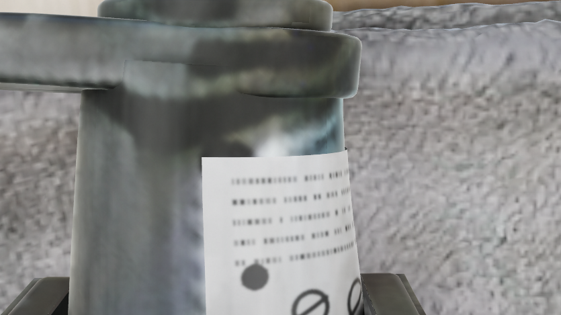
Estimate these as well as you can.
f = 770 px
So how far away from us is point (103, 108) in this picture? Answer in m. Depth: 0.091 m.
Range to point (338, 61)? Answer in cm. I'd estimate 9.6 cm.
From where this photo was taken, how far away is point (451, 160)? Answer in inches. About 6.3 in.
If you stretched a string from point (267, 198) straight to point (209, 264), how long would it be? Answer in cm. I get 1.0 cm.
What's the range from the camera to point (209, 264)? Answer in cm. Looks like 9.0 cm.
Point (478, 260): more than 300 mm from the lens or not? no
